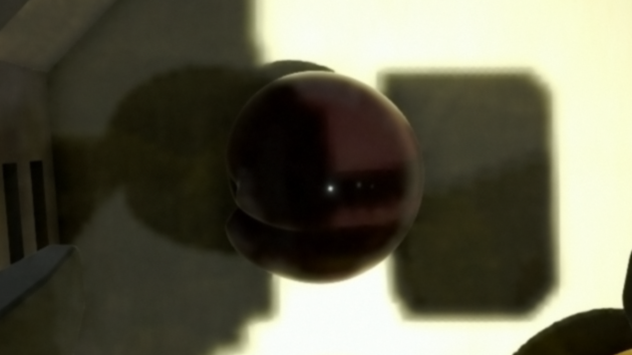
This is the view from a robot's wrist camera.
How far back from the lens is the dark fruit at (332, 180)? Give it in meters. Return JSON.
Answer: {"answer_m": 0.162}
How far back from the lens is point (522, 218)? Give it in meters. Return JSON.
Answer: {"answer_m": 0.218}
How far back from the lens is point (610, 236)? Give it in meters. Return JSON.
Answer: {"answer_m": 0.219}
